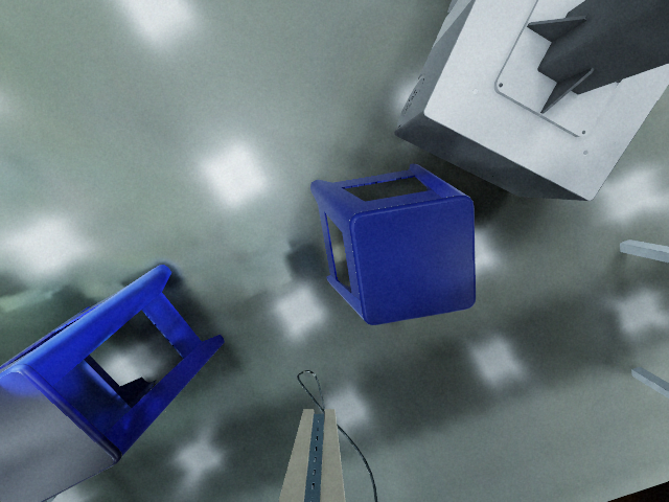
| farther item, point <94, 338> vs point <186, 318> | point <186, 318> |
| point <560, 283> observed depth (inches) | 41 |
| 3D distance between point <459, 373> and point <100, 322> (inches) | 50 |
| camera-nearest of point <100, 322> and point <459, 373> | point <100, 322> |
| point <590, 269> to point <186, 318> straight line (inches) | 63 |
| point <590, 269> depth value (inches) | 40 |
| distance from camera to point <425, 94> (inches) | 24 |
